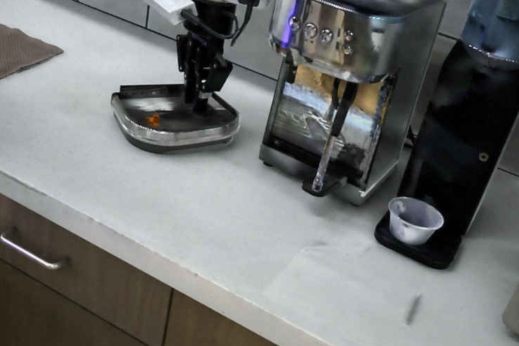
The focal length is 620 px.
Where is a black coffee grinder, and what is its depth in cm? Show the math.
Location: (466, 126)
Endpoints: (434, 86), (516, 122)
Apparent size = √((516 - 434)² + (122 - 86)²) = 90 px
Actual size ≈ 11.8 cm
Depth = focal length · actual size / apparent size = 620 · 11.8 / 90 = 81.3 cm
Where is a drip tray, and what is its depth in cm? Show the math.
Location: (154, 116)
Endpoints: (115, 119), (240, 119)
Apparent size = 240 - 115 = 125 px
Actual size ≈ 19.2 cm
Depth = focal length · actual size / apparent size = 620 · 19.2 / 125 = 95.2 cm
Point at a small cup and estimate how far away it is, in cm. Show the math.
Location: (409, 217)
Endpoints: (390, 221), (443, 221)
Apparent size = 443 - 390 = 53 px
Actual size ≈ 7.1 cm
Depth = focal length · actual size / apparent size = 620 · 7.1 / 53 = 83.1 cm
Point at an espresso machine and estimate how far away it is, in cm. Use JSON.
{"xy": [361, 19], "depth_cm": 70.6}
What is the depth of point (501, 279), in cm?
83.3
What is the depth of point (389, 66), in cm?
75.8
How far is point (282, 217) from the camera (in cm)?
84.8
